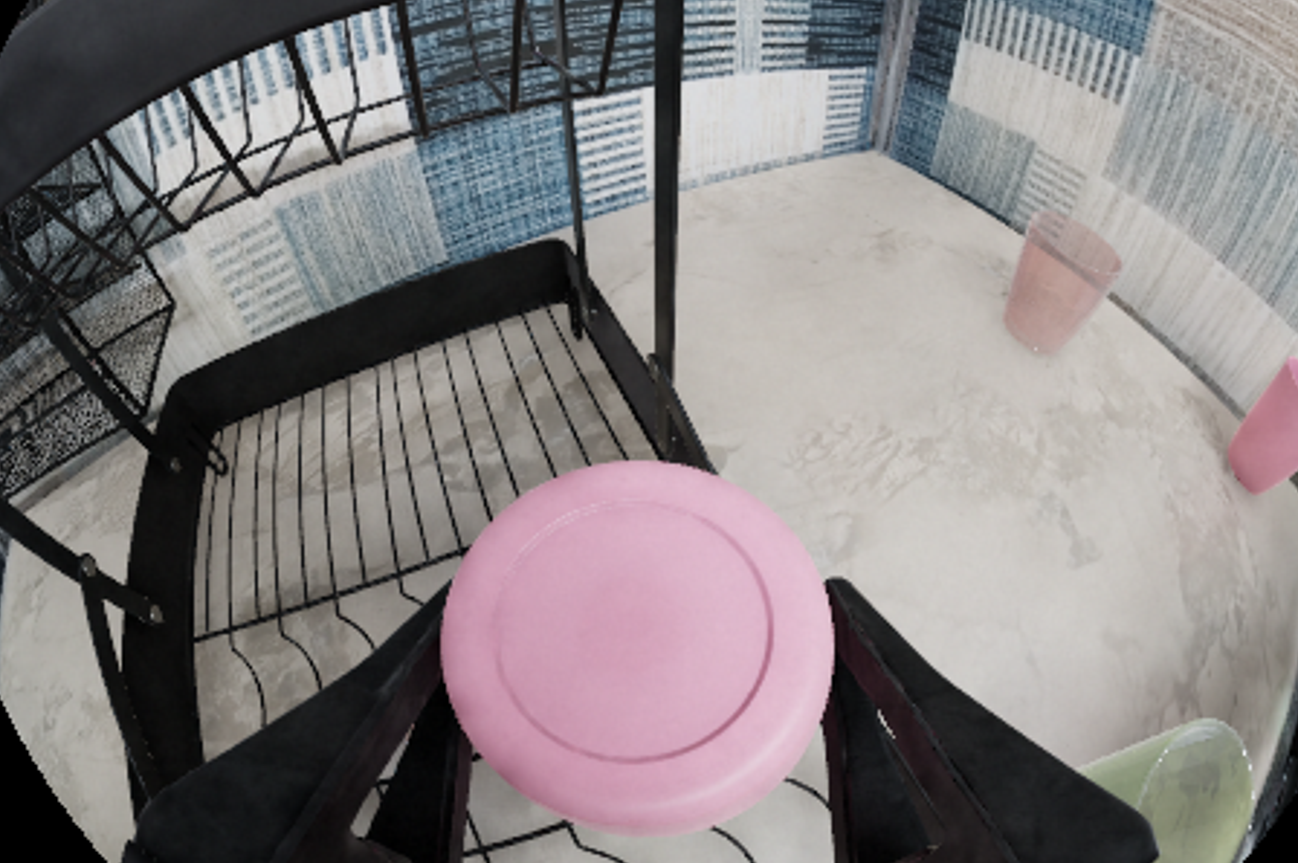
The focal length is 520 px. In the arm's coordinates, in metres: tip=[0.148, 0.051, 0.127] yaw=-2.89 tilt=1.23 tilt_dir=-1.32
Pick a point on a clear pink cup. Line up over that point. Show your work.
Clear pink cup: pixel (1058, 279)
Where the gripper would land: (658, 686)
Gap right in the picture ≈ 0.274 m
Gap up in the picture ≈ 0.208 m
Picture right, in the arm's axes = (cos(yaw), sin(yaw)) = (cos(-2.89), sin(-2.89)) = (-0.969, -0.249)
Picture up, in the arm's axes = (-sin(yaw), cos(yaw)) = (0.249, -0.969)
Move = gap right × picture right + gap up × picture up = 0.274 × (-0.969, -0.249) + 0.208 × (0.249, -0.969) = (-0.214, -0.270) m
Target = tip + move = (0.148, 0.051) + (-0.214, -0.270) = (-0.066, -0.219) m
Distance to move = √((-0.214)² + (-0.270)²) = 0.345 m
Already lined up (within 0.02 m)? 0.345 ≥ 0.02, so no
